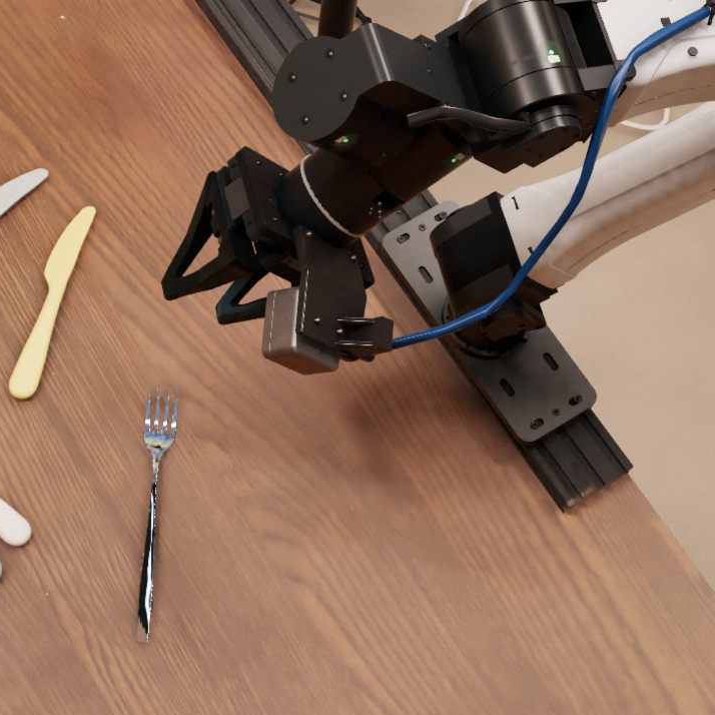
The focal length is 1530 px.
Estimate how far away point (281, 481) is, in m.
1.161
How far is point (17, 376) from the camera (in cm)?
118.3
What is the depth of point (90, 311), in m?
1.212
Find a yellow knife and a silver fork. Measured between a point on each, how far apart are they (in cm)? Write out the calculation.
Yellow knife: pixel (58, 260), depth ≈ 122.0 cm
Silver fork: pixel (157, 450), depth ≈ 116.6 cm
Offset in the image plane ≈ 16.9 cm
Depth offset = 122.0 - 116.6 = 5.4 cm
Straight-line distance = sqrt(offset in the image plane^2 + depth offset^2) = sqrt(16.9^2 + 5.4^2) = 17.7 cm
